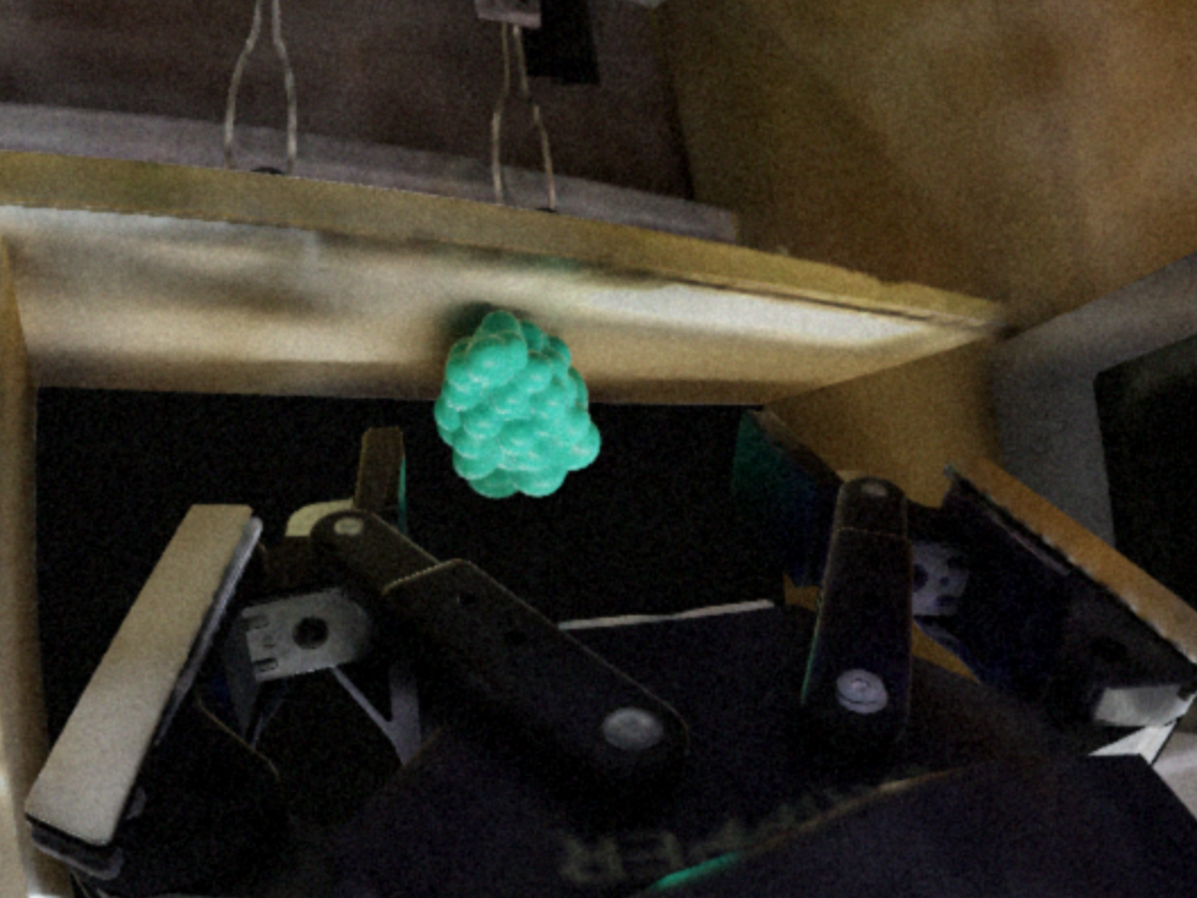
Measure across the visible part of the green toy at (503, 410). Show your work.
True size: about 3.9 cm
Edge pixels: (443, 438), (580, 375)
Size in the image = sqrt((580 - 443)^2 + (438 - 375)^2) = 151 px
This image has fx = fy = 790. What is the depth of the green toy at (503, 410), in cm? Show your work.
Distance from the camera = focal length * true size / size in the image = 790 * 3.9 / 151 = 20.4 cm
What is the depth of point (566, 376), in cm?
19.0
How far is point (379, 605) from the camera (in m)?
0.10
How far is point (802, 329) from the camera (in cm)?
22.2
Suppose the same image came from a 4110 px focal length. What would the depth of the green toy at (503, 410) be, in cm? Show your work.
Distance from the camera = focal length * true size / size in the image = 4110 * 3.9 / 151 = 106.2 cm
